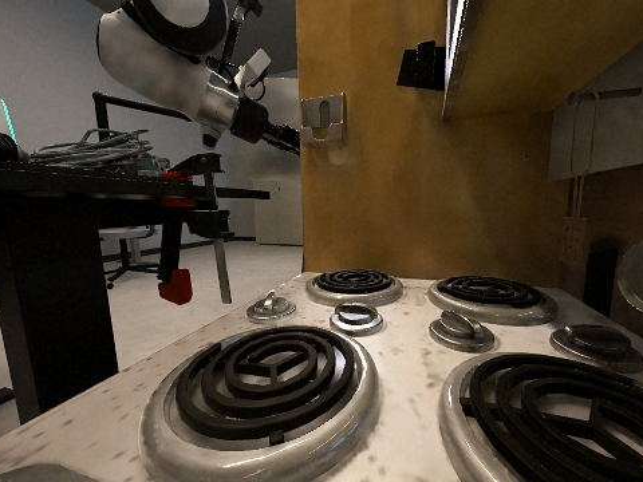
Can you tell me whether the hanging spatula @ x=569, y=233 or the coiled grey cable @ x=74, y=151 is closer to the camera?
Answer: the hanging spatula
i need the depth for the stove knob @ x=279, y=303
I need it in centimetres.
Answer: 28.6cm
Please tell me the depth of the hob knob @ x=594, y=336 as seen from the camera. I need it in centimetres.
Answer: 17.4cm
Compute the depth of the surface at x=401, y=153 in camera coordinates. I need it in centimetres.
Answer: 38.5cm
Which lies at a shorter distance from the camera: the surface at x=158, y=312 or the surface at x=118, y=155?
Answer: the surface at x=118, y=155
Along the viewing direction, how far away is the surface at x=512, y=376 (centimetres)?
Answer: 13.6cm
